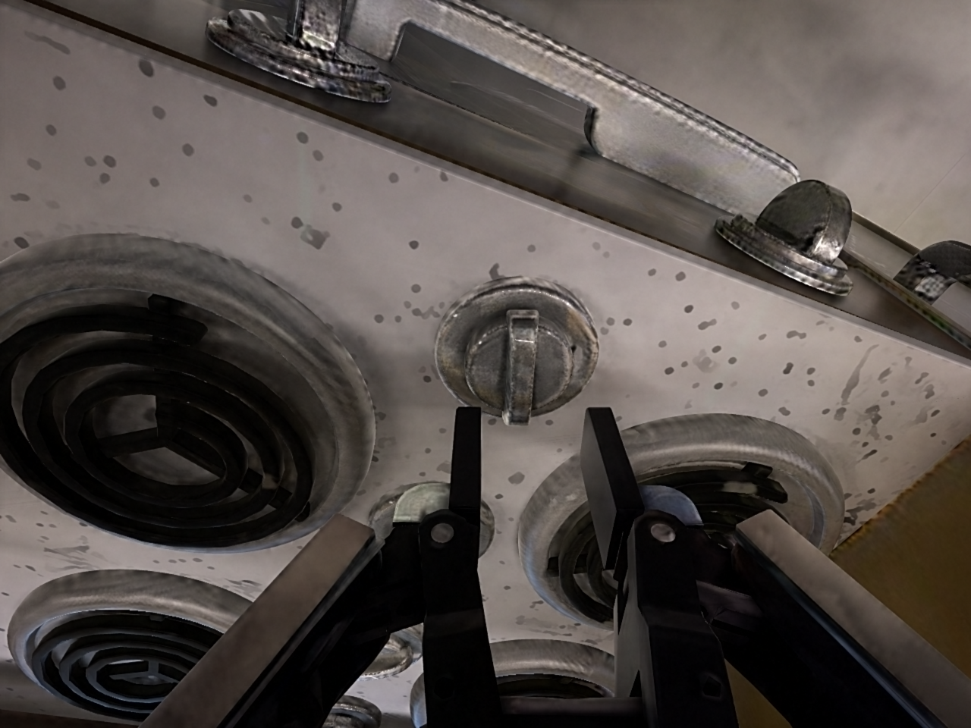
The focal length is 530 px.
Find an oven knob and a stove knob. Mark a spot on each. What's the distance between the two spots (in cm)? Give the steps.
Oven knob: at (300, 32), depth ≈ 15.1 cm
Stove knob: at (523, 351), depth ≈ 15.5 cm
Offset in the image plane ≈ 11.0 cm
Depth offset = 15.5 - 15.1 = 0.4 cm
Distance = √(offset in the image plane² + depth offset²) = √(11.0² + 0.4²) = 11.0 cm
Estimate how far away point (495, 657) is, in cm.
27.8
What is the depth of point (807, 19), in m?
0.602
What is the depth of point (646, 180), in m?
0.262
